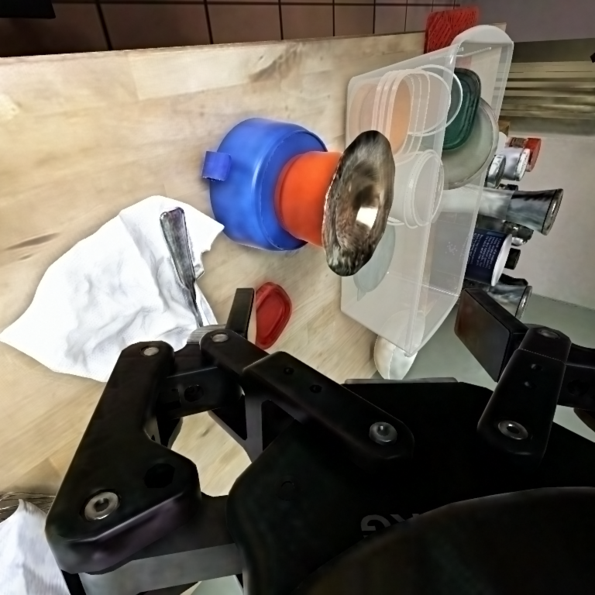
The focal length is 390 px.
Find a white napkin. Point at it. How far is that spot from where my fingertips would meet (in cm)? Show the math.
Where the fingertips would meet: pixel (352, 296), depth ≈ 17.3 cm
White napkin: pixel (89, 337), depth ≈ 24.4 cm
Forward = object depth − fingertip depth = 24.4 − 17.3 = 7.1 cm
Right of the fingertips ≈ -15.6 cm
Down from the fingertips ≈ 2.6 cm
Total distance = √(forward² + right² + down²) = √(7.1² + (-15.6)² + 2.6²) = 17.3 cm
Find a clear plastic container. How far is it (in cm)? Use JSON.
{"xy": [428, 268], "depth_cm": 59.2}
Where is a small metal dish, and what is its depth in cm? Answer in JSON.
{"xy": [343, 232], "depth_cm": 30.2}
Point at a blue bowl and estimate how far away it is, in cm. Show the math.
Pixel: (247, 168)
Opposite edges: (246, 245), (273, 120)
Apparent size = √((273 − 246)² + (245 − 120)²) = 128 px
Real size ≈ 9.9 cm
Depth = focal length × real size ÷ apparent size = 390 × 9.9 ÷ 128 = 30.2 cm
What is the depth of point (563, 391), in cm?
11.8
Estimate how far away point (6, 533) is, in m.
0.215
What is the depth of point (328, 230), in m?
0.251
